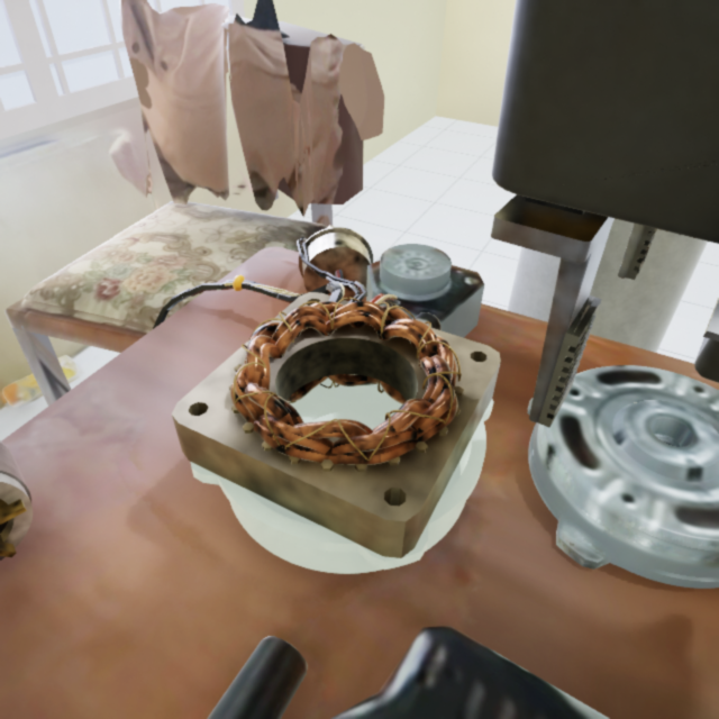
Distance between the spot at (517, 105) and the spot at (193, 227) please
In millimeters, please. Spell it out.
Nine hundred seventeen millimetres
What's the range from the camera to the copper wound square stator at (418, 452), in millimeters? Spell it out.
One hundred eighty-five millimetres
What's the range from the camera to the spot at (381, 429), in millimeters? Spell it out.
One hundred eighty millimetres
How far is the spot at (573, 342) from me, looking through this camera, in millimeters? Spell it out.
One hundred sixty-three millimetres
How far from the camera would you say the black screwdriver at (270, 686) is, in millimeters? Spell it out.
One hundred sixty-four millimetres
